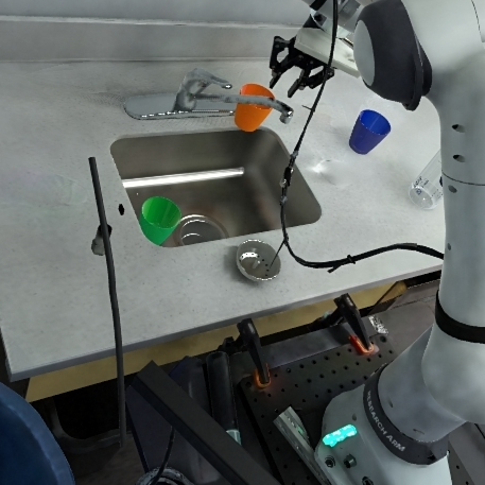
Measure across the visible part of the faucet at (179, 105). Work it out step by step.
True size ≈ 6.1 cm
Edges: (179, 87), (180, 117)
Size in the image = sqrt((180 - 179)^2 + (117 - 87)^2) = 30 px
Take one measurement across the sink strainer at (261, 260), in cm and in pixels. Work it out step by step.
True size ≈ 7.6 cm
Edges: (236, 260), (279, 260)
Size in the image = 279 - 236 = 43 px
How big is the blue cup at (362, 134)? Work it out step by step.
True size ≈ 9.9 cm
Edges: (350, 147), (381, 115)
Size in the image = sqrt((381 - 350)^2 + (147 - 115)^2) = 45 px
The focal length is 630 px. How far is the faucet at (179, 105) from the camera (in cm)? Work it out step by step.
Distance = focal length * true size / size in the image = 630 * 6.1 / 30 = 128.1 cm
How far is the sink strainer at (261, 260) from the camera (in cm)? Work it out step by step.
Distance = focal length * true size / size in the image = 630 * 7.6 / 43 = 111.3 cm
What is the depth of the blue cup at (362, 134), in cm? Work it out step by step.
Distance = focal length * true size / size in the image = 630 * 9.9 / 45 = 138.6 cm
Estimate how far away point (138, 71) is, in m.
1.333
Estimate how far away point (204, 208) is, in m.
1.363
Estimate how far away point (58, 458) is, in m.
0.819
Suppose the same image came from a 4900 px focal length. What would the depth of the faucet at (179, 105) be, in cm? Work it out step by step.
Distance = focal length * true size / size in the image = 4900 * 6.1 / 30 = 996.3 cm
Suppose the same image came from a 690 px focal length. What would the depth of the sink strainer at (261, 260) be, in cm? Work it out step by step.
Distance = focal length * true size / size in the image = 690 * 7.6 / 43 = 122.0 cm
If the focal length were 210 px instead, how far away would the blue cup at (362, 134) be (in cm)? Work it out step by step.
Distance = focal length * true size / size in the image = 210 * 9.9 / 45 = 46.2 cm
